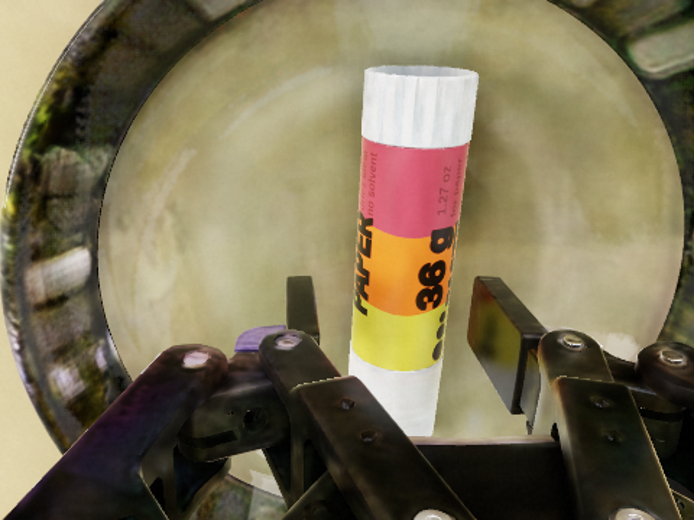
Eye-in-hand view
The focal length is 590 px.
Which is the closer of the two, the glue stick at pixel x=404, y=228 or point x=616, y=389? Point x=616, y=389
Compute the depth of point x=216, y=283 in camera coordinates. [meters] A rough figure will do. Approximately 0.19 m
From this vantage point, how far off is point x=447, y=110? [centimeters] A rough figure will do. Approximately 15 cm
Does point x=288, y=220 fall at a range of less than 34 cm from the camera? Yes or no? Yes
